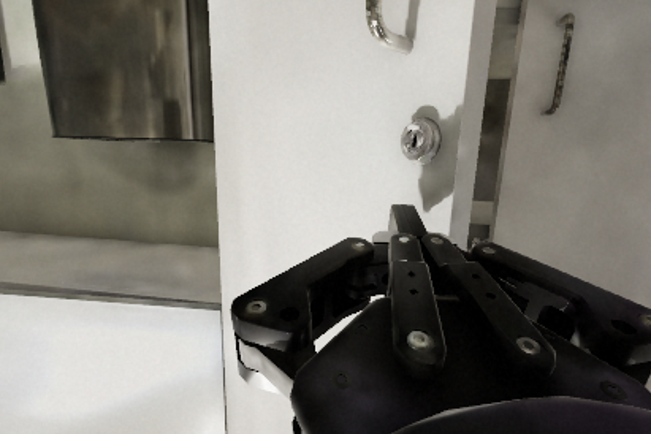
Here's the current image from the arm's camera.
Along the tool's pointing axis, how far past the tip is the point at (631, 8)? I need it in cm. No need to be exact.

28

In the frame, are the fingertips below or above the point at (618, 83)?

below

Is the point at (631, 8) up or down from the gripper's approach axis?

up

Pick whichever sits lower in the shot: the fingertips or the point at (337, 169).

the fingertips

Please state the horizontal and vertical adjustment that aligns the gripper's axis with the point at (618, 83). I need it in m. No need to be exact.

right by 0.29 and up by 0.06

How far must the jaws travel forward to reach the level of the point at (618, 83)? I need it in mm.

264

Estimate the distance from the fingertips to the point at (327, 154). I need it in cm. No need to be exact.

10

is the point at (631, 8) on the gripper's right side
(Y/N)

Y

